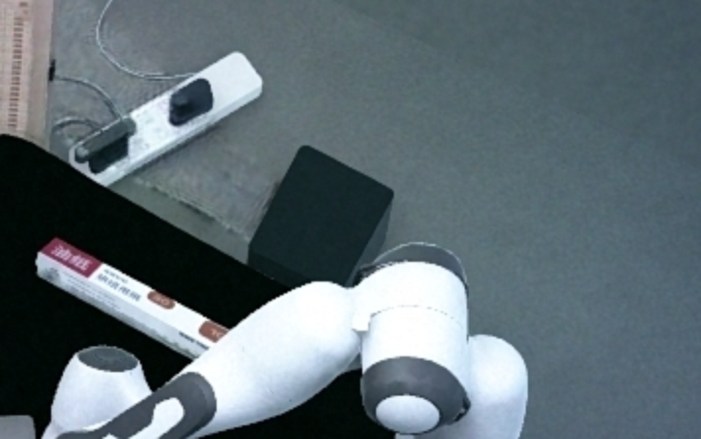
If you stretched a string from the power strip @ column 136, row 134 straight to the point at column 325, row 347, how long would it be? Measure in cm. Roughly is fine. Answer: approx. 199 cm
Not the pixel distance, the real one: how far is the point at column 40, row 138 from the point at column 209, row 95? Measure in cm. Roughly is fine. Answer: approx. 97 cm
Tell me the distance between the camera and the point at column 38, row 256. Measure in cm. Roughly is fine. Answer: approx. 445 cm
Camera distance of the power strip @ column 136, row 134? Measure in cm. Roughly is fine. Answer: approx. 556 cm
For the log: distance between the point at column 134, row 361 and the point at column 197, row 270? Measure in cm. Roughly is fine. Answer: approx. 65 cm
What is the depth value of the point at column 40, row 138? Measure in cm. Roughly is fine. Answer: approx. 466 cm
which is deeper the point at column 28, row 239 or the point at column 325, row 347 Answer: the point at column 28, row 239
